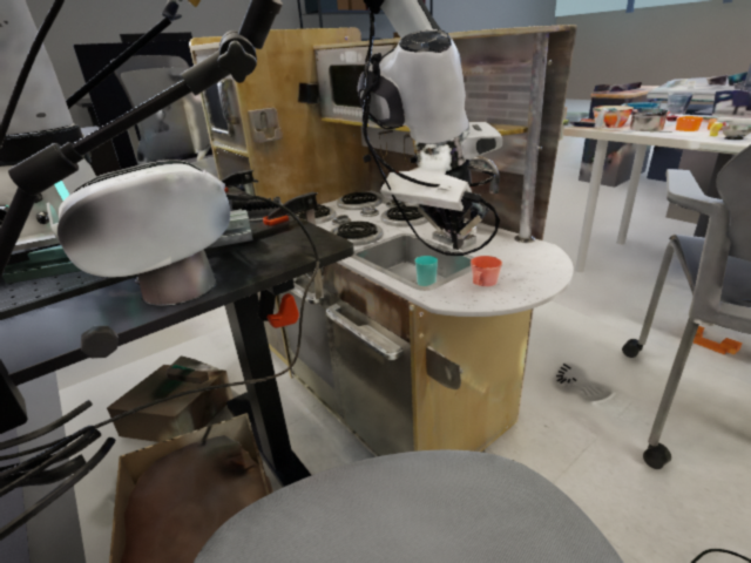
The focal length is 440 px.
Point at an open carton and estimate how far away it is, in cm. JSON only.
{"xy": [238, 424], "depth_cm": 87.1}
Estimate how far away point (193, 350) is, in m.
1.654
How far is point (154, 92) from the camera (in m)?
1.973
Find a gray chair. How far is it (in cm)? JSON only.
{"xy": [721, 277], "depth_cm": 90.8}
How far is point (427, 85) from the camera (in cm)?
57.7
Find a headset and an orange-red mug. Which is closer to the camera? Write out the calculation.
Headset: pixel (187, 198), depth ≈ 50.1 cm
Orange-red mug: pixel (484, 271), depth ≈ 79.5 cm
Comparison: 50.1 < 79.5
Closer to the camera: headset
